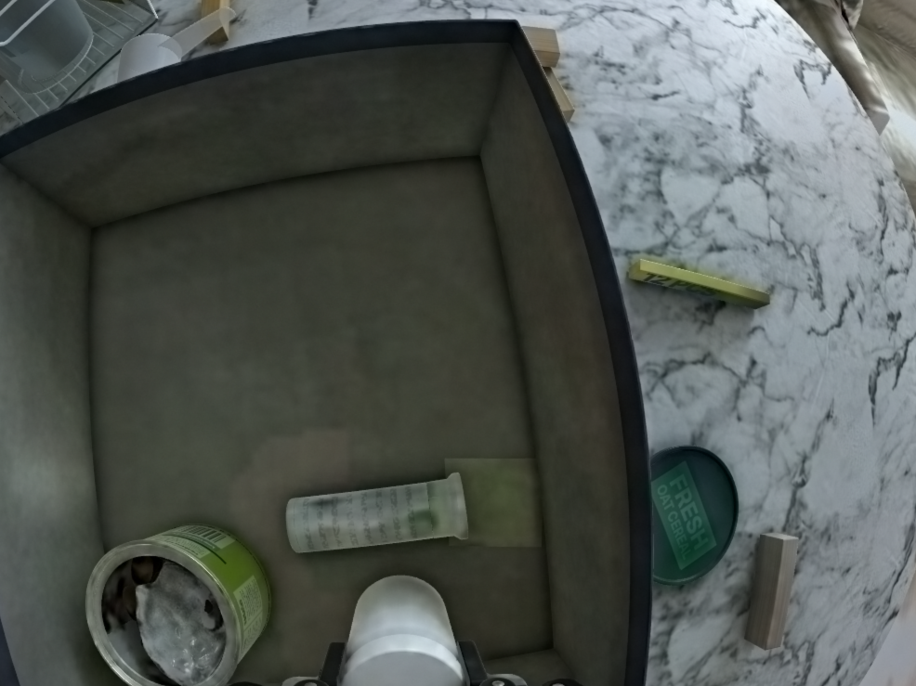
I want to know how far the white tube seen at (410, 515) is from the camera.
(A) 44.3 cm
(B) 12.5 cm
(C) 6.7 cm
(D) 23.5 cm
(D)
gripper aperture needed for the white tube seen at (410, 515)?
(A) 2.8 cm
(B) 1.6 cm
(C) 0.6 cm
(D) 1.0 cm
(A)
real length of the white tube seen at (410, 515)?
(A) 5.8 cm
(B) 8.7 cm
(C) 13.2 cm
(B)
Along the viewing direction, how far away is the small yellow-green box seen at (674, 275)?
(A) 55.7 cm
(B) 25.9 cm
(B)
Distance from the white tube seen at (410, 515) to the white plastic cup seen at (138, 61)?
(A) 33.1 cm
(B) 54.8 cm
(A)
